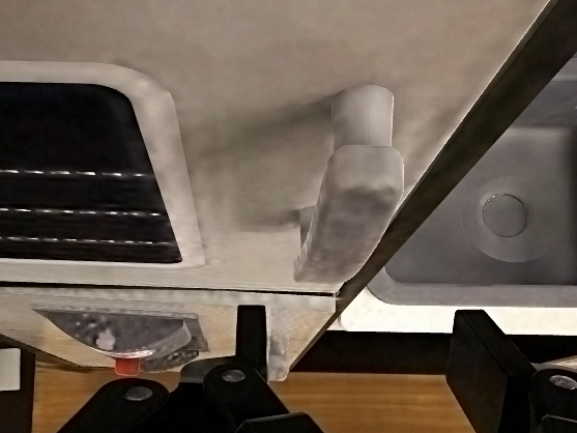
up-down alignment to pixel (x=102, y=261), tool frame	2.5 centimeters down
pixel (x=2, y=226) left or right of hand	left
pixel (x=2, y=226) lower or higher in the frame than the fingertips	higher
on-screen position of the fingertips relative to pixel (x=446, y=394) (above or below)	above
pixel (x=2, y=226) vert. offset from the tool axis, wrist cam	0.4 centimeters up
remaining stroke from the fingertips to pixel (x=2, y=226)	9.6 centimeters
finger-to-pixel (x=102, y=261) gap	17.2 centimeters
